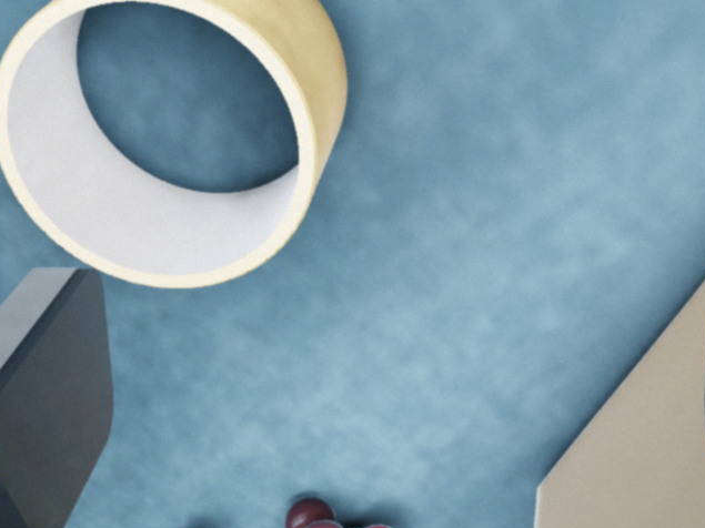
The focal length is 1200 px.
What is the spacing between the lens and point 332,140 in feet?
1.108

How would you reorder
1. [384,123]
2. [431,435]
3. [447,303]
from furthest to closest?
1. [431,435]
2. [447,303]
3. [384,123]

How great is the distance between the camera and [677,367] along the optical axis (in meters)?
0.350

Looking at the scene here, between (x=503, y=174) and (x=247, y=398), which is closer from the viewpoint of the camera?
(x=503, y=174)

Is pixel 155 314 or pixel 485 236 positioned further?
pixel 155 314

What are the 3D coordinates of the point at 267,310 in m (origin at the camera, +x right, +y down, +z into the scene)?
(-0.028, 0.015, 0.398)

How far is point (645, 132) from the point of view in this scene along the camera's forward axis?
1.141 feet

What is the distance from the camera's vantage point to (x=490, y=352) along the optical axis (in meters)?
0.393

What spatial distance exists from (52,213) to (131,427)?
121 mm

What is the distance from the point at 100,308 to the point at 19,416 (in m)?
0.029

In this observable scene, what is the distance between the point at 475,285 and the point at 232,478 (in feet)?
0.395

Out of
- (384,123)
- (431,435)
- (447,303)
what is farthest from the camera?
(431,435)

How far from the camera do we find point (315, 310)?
0.395m

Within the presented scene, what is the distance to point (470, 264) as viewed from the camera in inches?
14.88

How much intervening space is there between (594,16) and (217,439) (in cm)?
19.9

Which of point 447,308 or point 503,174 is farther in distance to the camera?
point 447,308

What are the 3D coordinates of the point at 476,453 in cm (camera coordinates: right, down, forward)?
(4.3, 6.5, 41.4)

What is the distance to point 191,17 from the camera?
352 mm

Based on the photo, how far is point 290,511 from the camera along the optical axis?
0.425 metres

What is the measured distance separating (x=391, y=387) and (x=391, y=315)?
0.029 meters

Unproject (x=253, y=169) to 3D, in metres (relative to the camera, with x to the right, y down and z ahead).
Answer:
(-0.030, -0.029, 0.373)

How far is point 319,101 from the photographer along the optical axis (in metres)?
0.315

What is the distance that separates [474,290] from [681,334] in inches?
2.59
